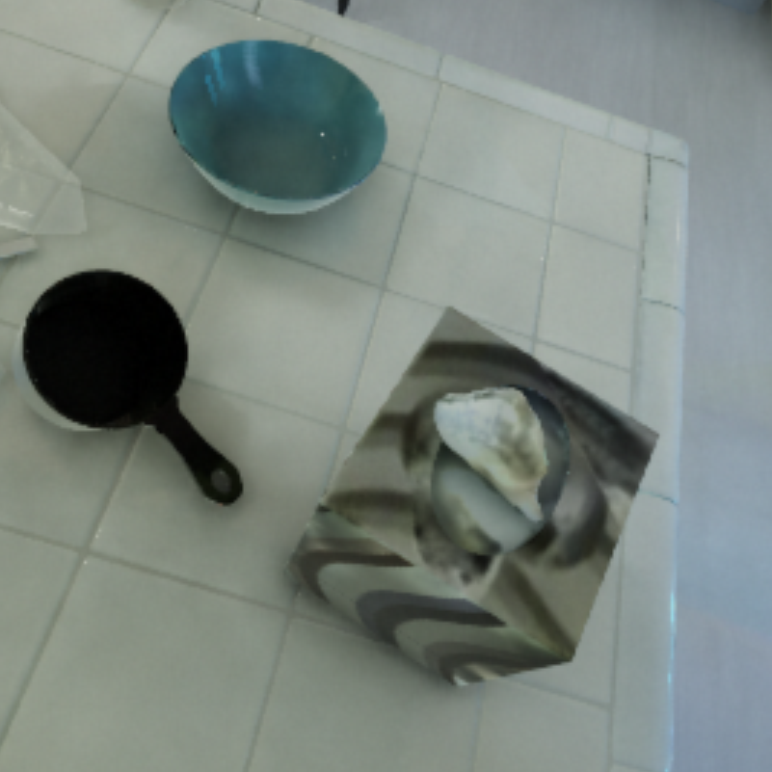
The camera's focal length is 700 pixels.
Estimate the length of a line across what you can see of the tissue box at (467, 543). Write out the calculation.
Actual span ≈ 16.1 cm
Edge pixels: (401, 652), (568, 378)
Span in the image = √((568 - 401)² + (652 - 378)²) = 321 px
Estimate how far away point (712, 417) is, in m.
1.654
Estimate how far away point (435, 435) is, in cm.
28.8
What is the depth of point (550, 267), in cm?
51.6
